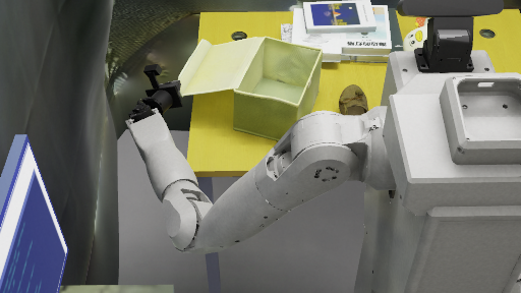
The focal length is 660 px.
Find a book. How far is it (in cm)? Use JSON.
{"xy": [358, 9], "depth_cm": 227.6}
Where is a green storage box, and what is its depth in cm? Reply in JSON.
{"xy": [265, 68], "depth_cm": 214.7}
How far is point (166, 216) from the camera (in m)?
1.499
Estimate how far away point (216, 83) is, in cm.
195.1
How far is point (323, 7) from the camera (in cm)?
228.6
